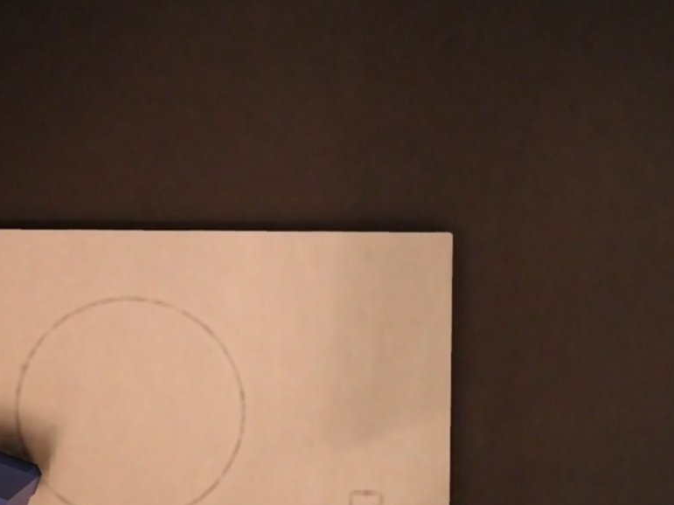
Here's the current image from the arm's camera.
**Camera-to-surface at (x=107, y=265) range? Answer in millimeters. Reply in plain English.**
The camera is separated from the surface at (x=107, y=265) by 202 mm.

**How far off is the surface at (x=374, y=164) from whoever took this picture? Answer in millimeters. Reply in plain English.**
In camera coordinates, the surface at (x=374, y=164) has a depth of 204 mm.

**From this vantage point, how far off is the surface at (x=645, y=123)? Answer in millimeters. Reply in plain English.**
The distance between the lens and the surface at (x=645, y=123) is 201 mm.

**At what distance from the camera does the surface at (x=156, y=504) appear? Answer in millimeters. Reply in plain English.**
The camera sees the surface at (x=156, y=504) at a depth of 206 mm.

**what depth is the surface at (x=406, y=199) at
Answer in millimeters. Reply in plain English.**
The distance from the camera to the surface at (x=406, y=199) is 205 mm.

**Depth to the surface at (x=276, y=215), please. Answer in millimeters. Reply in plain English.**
The surface at (x=276, y=215) sits 206 mm from the camera.

